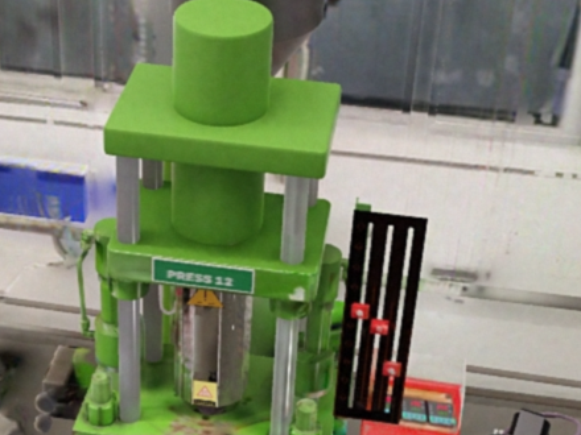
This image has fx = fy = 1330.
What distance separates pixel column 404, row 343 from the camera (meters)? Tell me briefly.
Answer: Seen from the camera, pixel column 404, row 343 lies at a depth of 2.13 metres.
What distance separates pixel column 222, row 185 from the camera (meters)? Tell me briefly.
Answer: Seen from the camera, pixel column 222, row 185 lies at a depth of 2.05 metres.
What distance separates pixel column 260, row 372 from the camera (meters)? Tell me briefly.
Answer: Seen from the camera, pixel column 260, row 372 lies at a depth of 2.45 metres.
